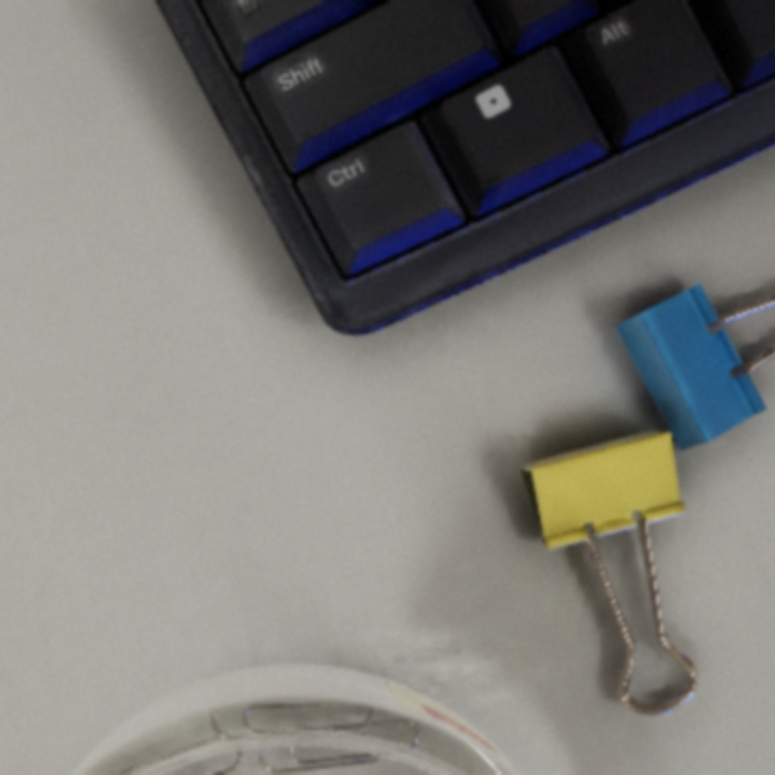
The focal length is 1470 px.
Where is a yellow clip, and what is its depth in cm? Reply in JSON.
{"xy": [610, 500], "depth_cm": 25.9}
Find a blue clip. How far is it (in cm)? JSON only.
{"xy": [674, 369], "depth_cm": 25.6}
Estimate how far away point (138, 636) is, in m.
0.264
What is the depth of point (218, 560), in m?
0.265
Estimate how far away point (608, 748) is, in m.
0.262
